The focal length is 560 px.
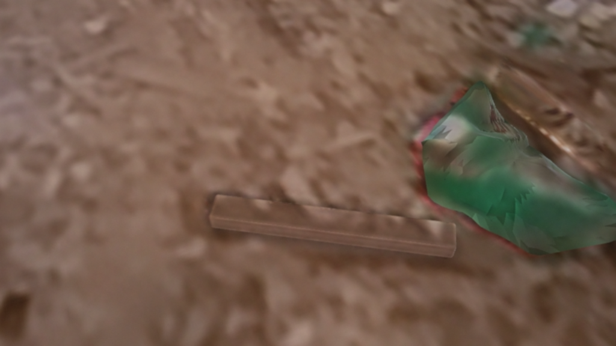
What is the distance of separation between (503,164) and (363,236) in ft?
0.167

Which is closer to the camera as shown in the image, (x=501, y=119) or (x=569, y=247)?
(x=569, y=247)

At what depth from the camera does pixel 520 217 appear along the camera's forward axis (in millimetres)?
160

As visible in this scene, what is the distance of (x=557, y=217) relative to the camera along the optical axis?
0.162 meters

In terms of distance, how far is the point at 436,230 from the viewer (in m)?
0.159

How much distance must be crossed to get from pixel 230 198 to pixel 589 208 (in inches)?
4.15

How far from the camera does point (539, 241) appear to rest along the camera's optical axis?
15.9 centimetres

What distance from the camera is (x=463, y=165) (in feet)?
0.585

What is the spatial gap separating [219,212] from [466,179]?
76mm

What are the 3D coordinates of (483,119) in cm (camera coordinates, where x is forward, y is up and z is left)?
(19.4, 1.9, -6.1)

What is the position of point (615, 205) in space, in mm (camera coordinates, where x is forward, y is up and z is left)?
(164, -10, -90)

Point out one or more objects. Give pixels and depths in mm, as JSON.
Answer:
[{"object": "green wrapper scrap", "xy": [498, 155], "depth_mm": 175}, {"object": "wooden stick", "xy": [318, 230], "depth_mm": 160}]

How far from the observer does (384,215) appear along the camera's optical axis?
163 mm

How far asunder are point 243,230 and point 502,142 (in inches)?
3.33

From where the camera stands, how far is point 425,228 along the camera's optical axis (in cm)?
16.0

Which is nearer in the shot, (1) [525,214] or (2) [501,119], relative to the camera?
(1) [525,214]

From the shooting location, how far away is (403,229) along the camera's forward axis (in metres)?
0.160
